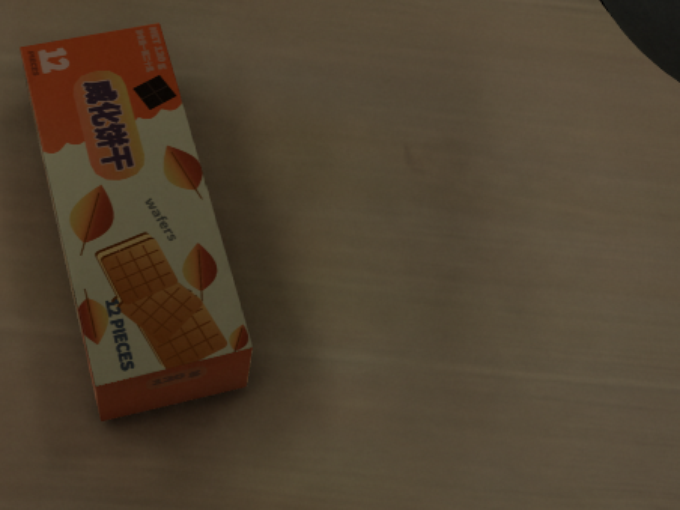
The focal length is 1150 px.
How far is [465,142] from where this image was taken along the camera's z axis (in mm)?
755

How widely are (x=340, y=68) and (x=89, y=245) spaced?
231 mm

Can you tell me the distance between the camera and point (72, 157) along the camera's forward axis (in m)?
0.651

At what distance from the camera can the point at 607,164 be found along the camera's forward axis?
0.761 meters

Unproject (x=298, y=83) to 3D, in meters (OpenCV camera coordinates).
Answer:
(-0.027, -0.113, 0.759)

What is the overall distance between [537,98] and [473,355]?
0.196 metres

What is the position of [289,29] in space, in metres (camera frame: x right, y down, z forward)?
(-0.034, -0.152, 0.779)

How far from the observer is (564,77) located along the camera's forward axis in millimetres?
789

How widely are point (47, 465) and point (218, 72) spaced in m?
0.282

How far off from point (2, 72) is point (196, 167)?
169 millimetres

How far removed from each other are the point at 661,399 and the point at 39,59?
16.52 inches

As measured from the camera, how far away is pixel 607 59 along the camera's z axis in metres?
0.801

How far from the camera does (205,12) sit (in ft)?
2.547

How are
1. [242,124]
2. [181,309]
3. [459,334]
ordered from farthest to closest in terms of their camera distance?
[242,124] > [459,334] > [181,309]

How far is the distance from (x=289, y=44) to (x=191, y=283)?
0.726 ft

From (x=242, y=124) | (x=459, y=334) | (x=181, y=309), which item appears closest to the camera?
(x=181, y=309)

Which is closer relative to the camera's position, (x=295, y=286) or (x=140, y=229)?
(x=140, y=229)

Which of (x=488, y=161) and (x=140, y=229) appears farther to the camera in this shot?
(x=488, y=161)

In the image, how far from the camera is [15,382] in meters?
0.641

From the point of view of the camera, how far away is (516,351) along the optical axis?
0.690 meters

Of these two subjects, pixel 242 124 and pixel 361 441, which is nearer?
pixel 361 441

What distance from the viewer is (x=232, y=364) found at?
2.041ft

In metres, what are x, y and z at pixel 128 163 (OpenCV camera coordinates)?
(-0.121, -0.052, 0.654)
